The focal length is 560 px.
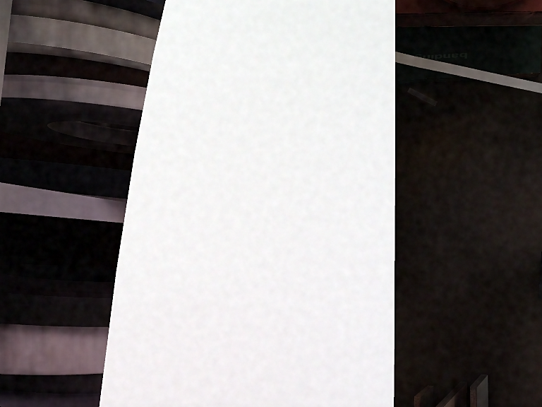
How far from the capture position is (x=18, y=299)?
0.452 metres

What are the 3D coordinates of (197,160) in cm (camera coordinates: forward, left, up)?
(6.0, 0.8, 0.5)

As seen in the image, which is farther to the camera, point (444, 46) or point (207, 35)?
point (444, 46)

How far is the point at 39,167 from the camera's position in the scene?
1.451ft

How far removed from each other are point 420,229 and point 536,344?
472 millimetres

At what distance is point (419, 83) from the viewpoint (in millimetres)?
1823

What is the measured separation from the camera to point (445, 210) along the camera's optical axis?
1774 mm

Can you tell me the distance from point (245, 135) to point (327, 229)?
1.4cm

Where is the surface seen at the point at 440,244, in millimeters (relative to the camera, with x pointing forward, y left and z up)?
(1772, -532, -130)

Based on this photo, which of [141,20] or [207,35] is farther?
[141,20]

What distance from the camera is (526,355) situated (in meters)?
1.683

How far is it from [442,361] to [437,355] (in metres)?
0.023

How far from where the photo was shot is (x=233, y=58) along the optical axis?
0.212ft

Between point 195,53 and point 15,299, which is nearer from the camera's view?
point 195,53

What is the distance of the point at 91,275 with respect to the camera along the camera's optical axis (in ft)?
2.388

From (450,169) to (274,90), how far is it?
1810 millimetres

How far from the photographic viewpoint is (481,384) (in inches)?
63.55
